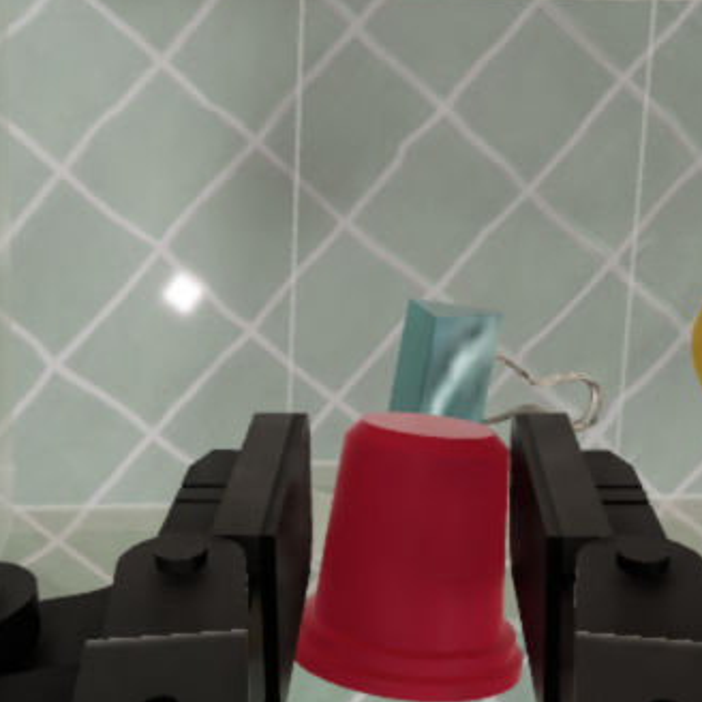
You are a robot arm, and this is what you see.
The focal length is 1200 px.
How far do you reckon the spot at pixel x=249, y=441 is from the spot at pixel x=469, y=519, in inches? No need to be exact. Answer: 1
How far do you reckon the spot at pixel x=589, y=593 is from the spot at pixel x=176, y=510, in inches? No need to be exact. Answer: 2
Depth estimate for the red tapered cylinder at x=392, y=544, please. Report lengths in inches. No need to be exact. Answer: 6
